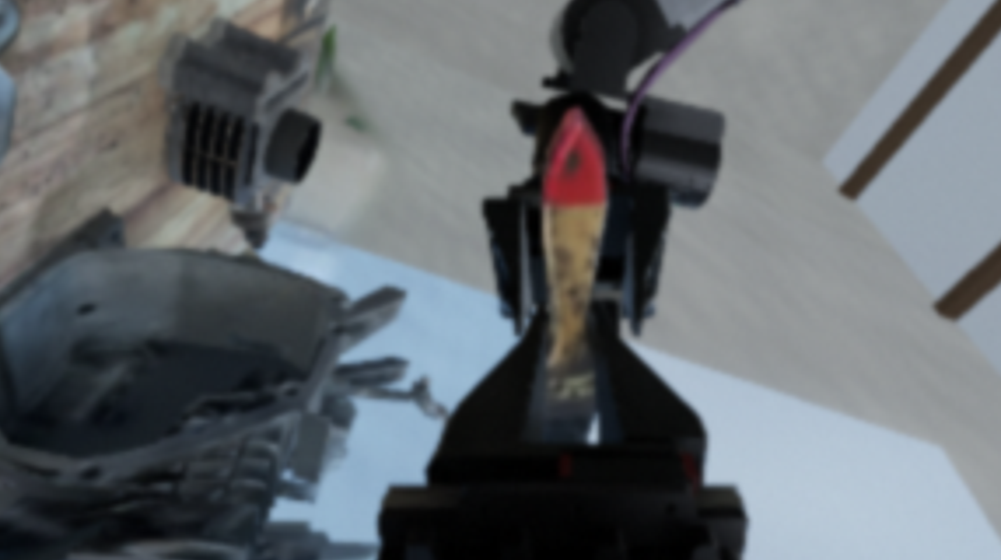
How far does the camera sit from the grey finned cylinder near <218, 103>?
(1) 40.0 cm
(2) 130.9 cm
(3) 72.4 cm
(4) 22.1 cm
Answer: 1
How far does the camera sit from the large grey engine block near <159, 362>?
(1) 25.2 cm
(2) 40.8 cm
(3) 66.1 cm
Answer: 2
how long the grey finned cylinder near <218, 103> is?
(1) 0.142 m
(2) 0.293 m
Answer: 1
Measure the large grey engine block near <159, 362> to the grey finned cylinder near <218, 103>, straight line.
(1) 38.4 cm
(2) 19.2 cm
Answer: 2
